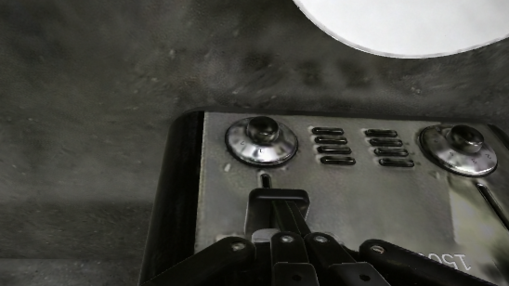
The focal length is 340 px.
The gripper needs to line up with the spot at pixel 369,201; what side-to-side move does that take?
Answer:
right: 60 mm
gripper axis vs the spot at pixel 324,201: inside 20 mm? Answer yes or no.
Answer:
no
how far away is the spot at pixel 324,201 from the camera in this shot
Answer:
about 204 mm
Tell me the distance from the viewpoint to the spot at pixel 369,201.
Answer:
about 206 mm
